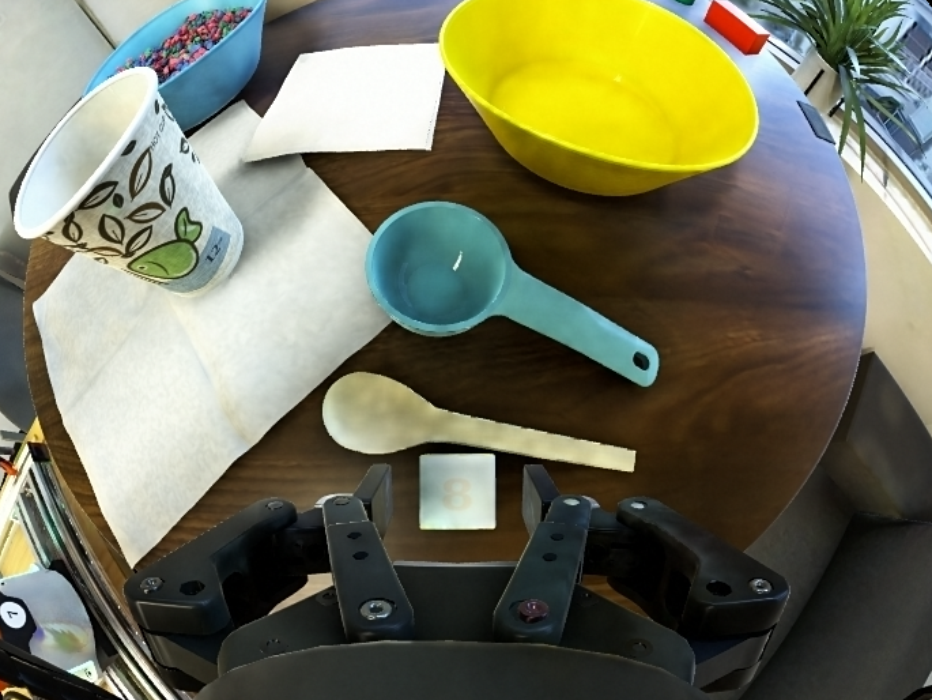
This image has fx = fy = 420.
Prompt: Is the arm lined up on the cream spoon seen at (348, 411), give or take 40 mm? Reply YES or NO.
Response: NO

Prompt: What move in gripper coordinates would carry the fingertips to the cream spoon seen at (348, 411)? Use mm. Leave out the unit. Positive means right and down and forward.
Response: [-51, -25, +28]

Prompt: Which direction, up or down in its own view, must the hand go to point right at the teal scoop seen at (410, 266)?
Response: up

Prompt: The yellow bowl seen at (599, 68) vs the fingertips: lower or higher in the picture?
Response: higher

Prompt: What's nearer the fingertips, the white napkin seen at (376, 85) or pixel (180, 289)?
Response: pixel (180, 289)

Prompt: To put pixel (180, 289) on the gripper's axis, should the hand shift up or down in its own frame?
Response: up

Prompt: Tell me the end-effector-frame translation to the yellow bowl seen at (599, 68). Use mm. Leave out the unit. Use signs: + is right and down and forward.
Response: [+97, -251, +91]

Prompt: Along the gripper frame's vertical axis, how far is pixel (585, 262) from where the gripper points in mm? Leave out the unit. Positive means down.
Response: -99

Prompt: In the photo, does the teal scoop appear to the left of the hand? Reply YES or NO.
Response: YES

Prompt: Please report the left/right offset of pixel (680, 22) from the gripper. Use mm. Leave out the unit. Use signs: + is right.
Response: +140

